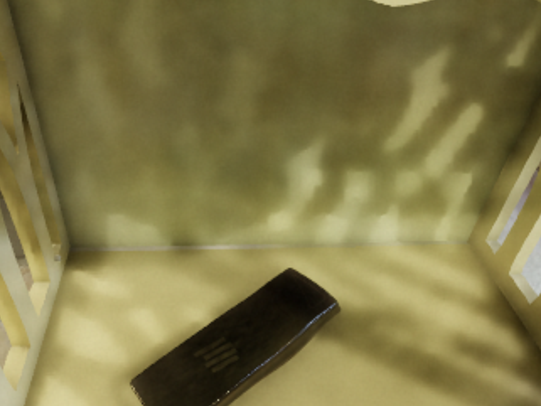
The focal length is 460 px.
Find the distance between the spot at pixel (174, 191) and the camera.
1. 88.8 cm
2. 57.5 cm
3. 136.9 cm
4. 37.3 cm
4
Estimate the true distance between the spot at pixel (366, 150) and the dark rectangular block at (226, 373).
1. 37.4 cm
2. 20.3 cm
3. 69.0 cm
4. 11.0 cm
2
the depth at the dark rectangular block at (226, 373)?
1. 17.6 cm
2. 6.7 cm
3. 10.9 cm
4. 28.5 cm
4
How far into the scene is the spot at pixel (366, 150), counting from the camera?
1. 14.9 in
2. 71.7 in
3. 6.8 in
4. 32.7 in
1
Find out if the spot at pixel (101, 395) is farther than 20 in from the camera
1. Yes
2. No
2
